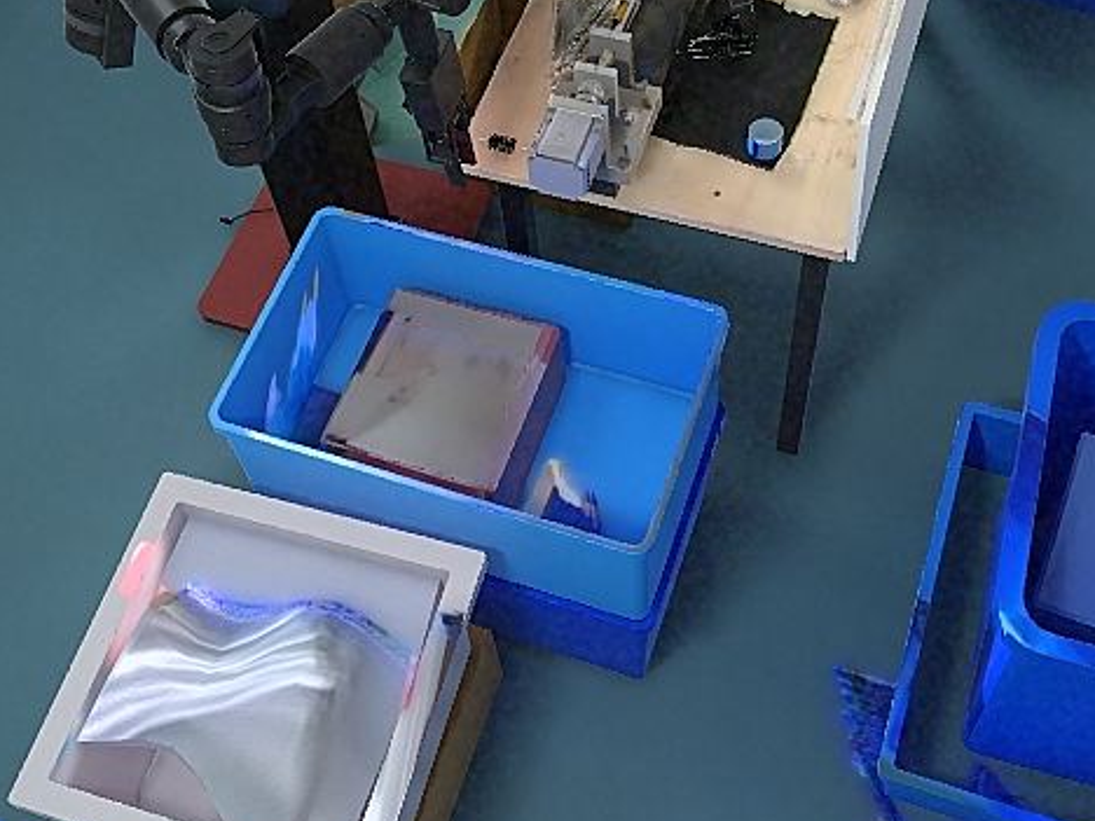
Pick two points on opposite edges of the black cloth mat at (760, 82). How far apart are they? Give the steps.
Real size ≈ 22.5 cm
Edge pixels: (673, 53), (809, 98)
Size in the image = √((809 - 673)² + (98 - 53)²) = 143 px
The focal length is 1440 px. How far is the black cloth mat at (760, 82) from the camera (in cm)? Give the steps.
Depth = focal length × real size / size in the image = 1440 × 22.5 / 143 = 226.6 cm
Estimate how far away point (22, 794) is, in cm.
189.3
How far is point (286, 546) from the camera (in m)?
2.096
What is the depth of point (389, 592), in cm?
203.8
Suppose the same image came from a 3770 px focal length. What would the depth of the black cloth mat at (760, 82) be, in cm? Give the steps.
Depth = focal length × real size / size in the image = 3770 × 22.5 / 143 = 593.2 cm
